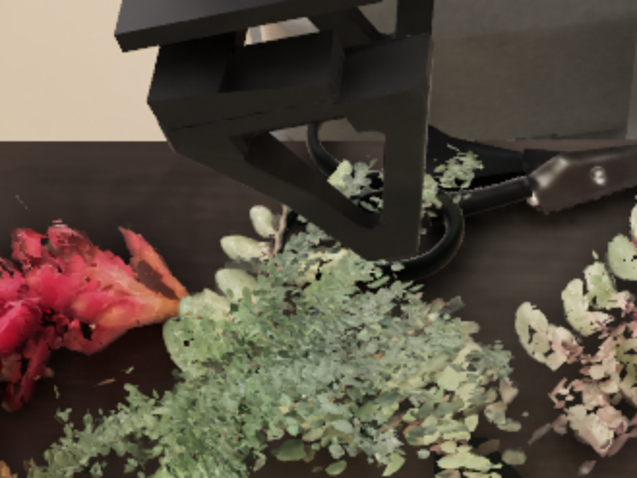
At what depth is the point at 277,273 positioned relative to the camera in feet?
2.59

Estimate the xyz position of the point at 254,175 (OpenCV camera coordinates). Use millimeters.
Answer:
(-16, -16, 676)

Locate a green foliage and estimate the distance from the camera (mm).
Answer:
(258, 364), 789 mm

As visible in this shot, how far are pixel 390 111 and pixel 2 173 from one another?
31.8 centimetres

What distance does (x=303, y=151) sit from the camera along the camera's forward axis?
0.94 meters

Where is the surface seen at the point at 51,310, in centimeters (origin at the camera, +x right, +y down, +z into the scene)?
(-8.9, 2.4, 91.0)

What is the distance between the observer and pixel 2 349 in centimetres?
86.8

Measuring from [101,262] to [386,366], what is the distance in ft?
0.52

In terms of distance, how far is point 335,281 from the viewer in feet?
2.51

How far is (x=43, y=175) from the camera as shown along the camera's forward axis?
93.9 centimetres

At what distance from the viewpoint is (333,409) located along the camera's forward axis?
29.93 inches

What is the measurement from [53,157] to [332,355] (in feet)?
0.72

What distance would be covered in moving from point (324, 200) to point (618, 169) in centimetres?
25.4

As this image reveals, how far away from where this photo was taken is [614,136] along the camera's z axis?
1.50 m

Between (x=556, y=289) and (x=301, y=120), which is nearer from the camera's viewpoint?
(x=301, y=120)

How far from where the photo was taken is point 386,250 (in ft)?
2.32

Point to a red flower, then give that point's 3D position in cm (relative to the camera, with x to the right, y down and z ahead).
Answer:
(0,316), at (-10.0, 2.5, 86.8)
